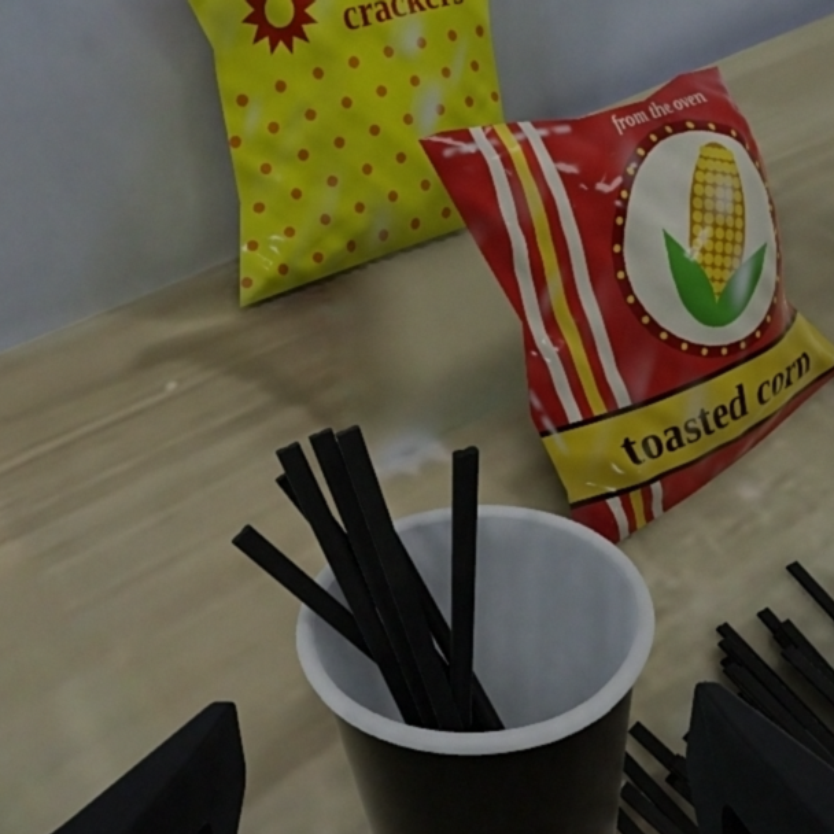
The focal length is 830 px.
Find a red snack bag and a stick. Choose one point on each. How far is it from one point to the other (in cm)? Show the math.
Red snack bag: at (678, 194), depth: about 25.6 cm
Stick: at (364, 478), depth: about 14.8 cm
Difference across the image: about 12.0 cm
Depth difference = 25.6 - 14.8 = 10.8 cm
Straight-line distance = sqrt(difference across the image^2 + depth difference^2) = sqrt(12.0^2 + 10.8^2) = 16.1 cm
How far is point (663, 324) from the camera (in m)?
0.264
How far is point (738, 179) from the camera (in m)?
0.263
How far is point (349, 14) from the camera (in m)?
0.307
